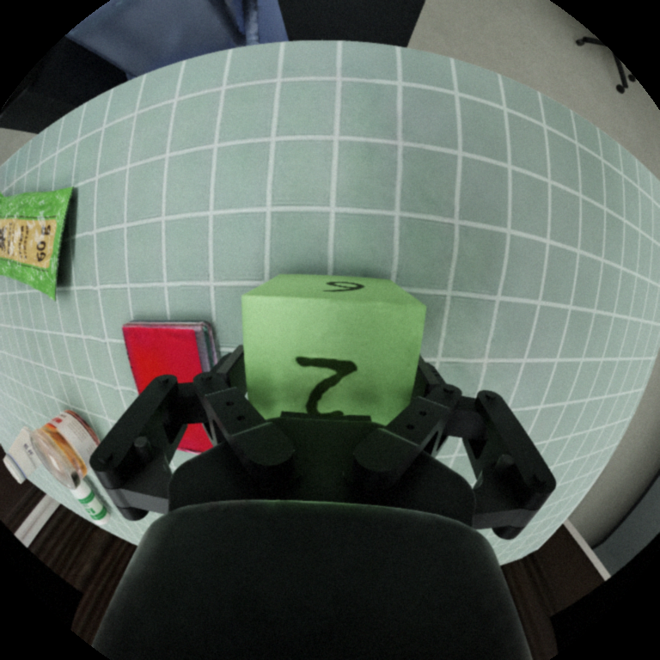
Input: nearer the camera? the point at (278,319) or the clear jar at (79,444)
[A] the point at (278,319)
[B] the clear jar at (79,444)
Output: A
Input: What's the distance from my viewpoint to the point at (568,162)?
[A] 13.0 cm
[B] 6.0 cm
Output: A
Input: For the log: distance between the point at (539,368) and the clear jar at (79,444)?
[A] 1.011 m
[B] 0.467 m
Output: B
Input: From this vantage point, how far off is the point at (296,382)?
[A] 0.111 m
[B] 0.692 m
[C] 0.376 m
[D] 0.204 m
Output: A
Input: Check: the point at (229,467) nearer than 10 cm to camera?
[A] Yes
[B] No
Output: A
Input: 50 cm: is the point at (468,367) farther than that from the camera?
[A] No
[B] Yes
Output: A
